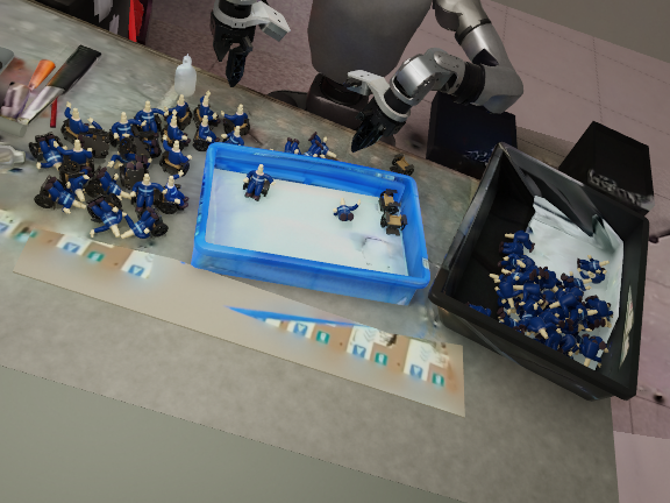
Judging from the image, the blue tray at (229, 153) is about 369 millimeters long.
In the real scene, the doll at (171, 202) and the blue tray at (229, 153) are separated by 138 millimeters, point to point.
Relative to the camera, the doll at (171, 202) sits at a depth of 925 millimeters.
